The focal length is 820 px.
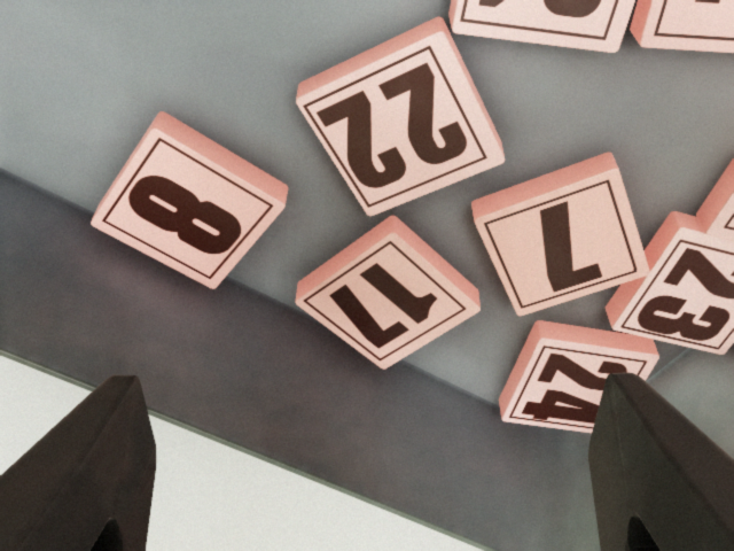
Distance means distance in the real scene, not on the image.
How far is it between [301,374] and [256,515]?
0.290ft

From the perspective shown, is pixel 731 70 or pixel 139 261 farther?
pixel 139 261

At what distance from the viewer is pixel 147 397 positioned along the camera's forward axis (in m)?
0.16

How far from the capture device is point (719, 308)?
0.18m

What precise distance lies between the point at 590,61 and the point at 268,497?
0.16 m

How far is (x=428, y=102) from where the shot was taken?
0.15 meters

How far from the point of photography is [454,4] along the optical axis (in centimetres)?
14.1

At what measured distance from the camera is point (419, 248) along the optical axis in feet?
0.58

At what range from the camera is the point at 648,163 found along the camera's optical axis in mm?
167

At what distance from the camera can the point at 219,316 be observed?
0.18m

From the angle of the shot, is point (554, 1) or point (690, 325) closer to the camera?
point (554, 1)

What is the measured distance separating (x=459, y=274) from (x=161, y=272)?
0.07m

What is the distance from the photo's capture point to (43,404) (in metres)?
0.22

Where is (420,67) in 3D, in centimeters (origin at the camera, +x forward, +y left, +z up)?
(14.7, -0.9, 3.7)

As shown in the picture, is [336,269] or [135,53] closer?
[135,53]

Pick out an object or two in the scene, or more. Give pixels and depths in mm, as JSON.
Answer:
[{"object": "number tile", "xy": [148, 210], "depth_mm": 169}]

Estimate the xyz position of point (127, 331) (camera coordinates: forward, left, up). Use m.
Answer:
(0.169, 0.049, -0.011)

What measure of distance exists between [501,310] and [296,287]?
48 millimetres
